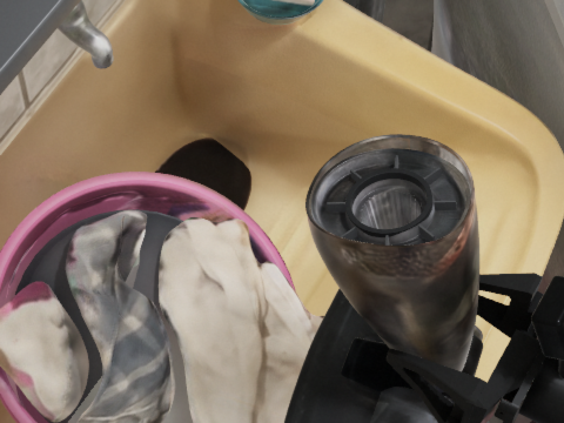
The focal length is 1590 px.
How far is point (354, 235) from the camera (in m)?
1.059
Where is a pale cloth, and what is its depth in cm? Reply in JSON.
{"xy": [58, 356], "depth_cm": 127.6}
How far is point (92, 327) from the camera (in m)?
1.248
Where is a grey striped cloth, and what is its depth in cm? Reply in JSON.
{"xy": [135, 324], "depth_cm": 125.9}
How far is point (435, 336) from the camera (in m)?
1.110
